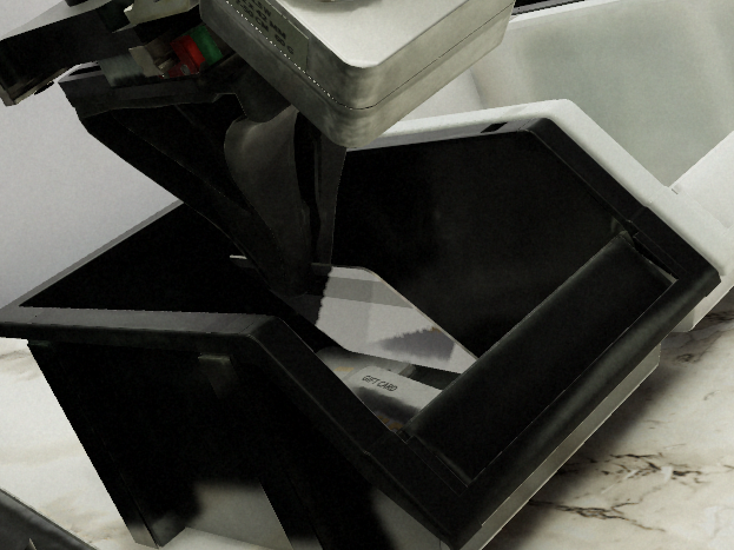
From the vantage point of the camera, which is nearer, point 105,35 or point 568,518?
point 105,35

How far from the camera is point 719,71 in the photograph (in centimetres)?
44.9

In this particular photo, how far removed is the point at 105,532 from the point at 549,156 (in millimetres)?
189

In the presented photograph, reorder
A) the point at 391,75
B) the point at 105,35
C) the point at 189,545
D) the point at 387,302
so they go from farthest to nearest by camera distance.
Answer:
1. the point at 189,545
2. the point at 387,302
3. the point at 105,35
4. the point at 391,75

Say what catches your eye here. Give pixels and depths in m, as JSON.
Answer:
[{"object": "silver card", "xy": [374, 306], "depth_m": 0.355}]

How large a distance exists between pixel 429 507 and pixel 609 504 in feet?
0.204

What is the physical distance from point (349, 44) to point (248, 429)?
0.140 m

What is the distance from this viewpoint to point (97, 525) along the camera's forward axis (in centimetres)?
42.5

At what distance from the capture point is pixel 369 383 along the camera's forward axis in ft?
1.390

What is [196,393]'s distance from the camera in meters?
0.342

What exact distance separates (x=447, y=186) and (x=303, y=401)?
121mm

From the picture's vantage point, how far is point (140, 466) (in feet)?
1.270

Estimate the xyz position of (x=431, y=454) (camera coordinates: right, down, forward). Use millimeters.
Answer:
(15, 40, 289)

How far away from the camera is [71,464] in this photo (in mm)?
482

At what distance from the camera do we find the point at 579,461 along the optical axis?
34.5 cm

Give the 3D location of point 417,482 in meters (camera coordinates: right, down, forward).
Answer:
(0.011, 0.046, 0.284)

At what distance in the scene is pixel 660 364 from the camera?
37.6 cm
